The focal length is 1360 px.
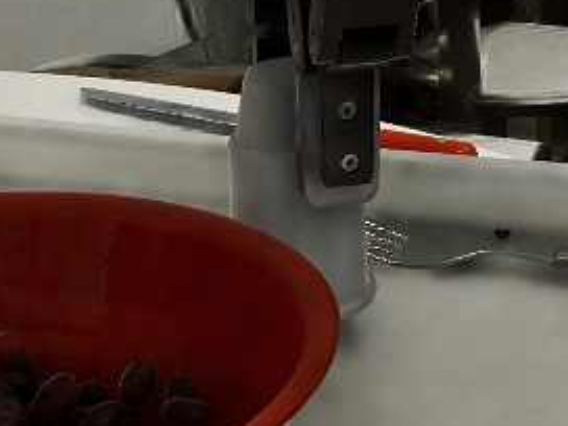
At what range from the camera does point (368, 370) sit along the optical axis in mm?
393

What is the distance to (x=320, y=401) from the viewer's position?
1.240 feet

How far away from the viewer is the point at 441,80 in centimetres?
162.4

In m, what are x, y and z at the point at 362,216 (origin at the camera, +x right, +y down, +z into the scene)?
(0.023, 0.001, 0.399)

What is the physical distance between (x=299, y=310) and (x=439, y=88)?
52.89 inches

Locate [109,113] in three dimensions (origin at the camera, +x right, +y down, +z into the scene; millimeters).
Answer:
(-80, -46, 645)

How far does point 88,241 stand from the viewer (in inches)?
14.47

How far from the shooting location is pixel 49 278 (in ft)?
1.213

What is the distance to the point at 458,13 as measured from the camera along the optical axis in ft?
5.195

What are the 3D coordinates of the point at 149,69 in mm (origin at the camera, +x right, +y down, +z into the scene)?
(-114, -123, 1186)

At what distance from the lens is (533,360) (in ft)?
1.298

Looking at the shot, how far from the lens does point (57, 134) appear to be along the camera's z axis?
1.720 feet

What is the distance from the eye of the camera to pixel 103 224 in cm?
36.6
